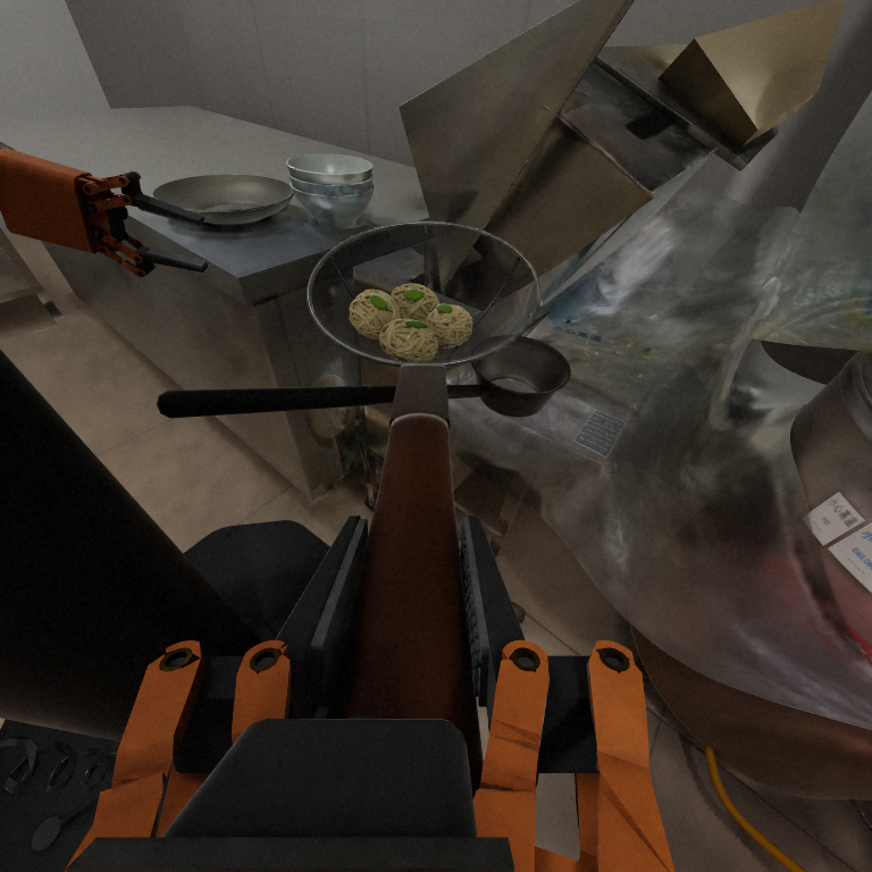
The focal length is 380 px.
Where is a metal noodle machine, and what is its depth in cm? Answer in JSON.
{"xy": [476, 136], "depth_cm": 48.3}
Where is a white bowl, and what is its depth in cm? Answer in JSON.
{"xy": [319, 174], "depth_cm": 69.7}
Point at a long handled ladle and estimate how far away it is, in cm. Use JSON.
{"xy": [530, 353], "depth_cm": 64.6}
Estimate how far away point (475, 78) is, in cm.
44.5
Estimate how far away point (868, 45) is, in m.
0.677
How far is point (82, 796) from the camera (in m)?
0.474
